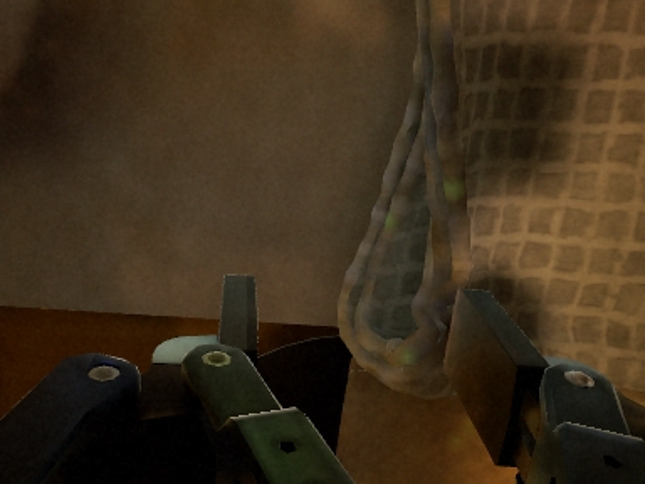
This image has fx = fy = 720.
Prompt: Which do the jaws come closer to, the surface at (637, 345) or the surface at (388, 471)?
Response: The surface at (388, 471)

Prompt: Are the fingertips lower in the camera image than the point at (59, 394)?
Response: No

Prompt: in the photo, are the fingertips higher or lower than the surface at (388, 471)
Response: Higher

